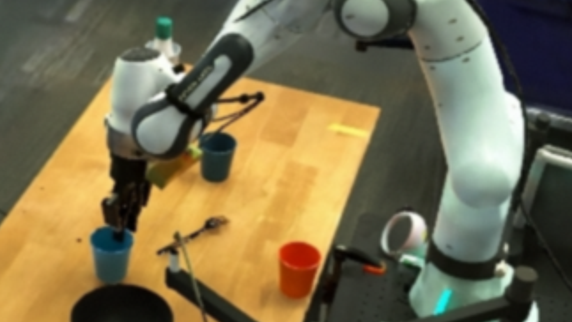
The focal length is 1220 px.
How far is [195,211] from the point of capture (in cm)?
236.9

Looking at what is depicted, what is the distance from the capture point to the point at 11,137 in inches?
148.48

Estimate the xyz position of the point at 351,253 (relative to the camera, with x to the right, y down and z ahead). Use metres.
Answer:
(0.122, 0.173, 2.259)

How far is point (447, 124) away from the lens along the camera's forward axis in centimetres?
188.2

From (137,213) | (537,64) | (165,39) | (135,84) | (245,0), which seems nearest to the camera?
(245,0)

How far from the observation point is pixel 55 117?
388.4 cm

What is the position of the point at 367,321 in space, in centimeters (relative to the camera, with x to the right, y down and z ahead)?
(14.4, 28.4, 215.2)

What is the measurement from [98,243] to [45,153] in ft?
5.288

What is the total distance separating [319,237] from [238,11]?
0.621m

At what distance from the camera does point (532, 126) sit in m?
2.335

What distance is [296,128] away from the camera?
2642 millimetres

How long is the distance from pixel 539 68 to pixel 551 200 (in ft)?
3.149

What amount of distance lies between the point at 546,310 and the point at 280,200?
559 mm

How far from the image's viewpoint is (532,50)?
10.438 ft

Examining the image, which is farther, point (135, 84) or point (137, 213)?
point (137, 213)

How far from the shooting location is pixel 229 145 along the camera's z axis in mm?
2454
